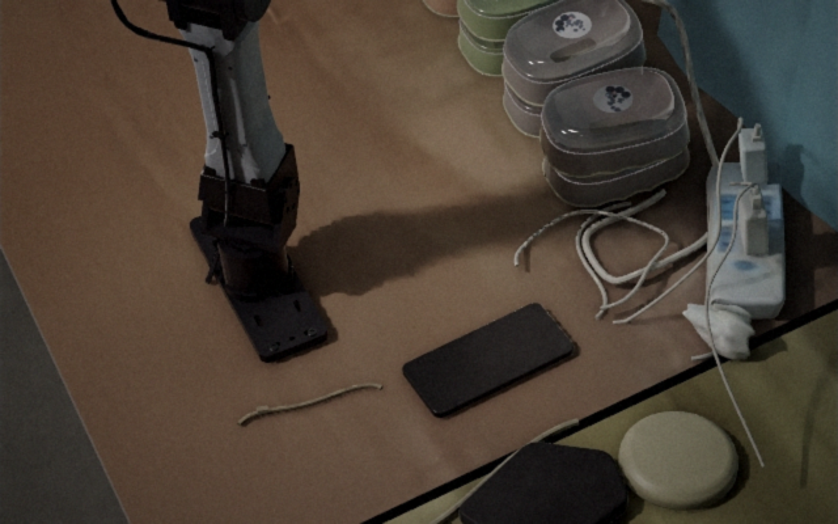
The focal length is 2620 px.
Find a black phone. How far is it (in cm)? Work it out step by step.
Position in the image: (507, 339)
Edges: (416, 394), (557, 325)
Span in the image = sqrt((557 - 416)^2 + (394 - 325)^2) = 157 px
Real span: about 15.0 cm
Distance from the camera = focal length * real span / span in the image = 2620 * 15.0 / 157 = 250.3 cm
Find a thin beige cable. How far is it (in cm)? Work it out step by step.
Position in the image: (241, 422)
Edges: (240, 418), (375, 383)
Span in the image = sqrt((375 - 240)^2 + (418 - 383)^2) = 139 px
Real span: about 12.8 cm
Distance from the camera = focal length * real span / span in the image = 2620 * 12.8 / 139 = 241.3 cm
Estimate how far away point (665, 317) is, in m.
2.449
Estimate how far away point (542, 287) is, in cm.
248.7
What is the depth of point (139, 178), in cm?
262.8
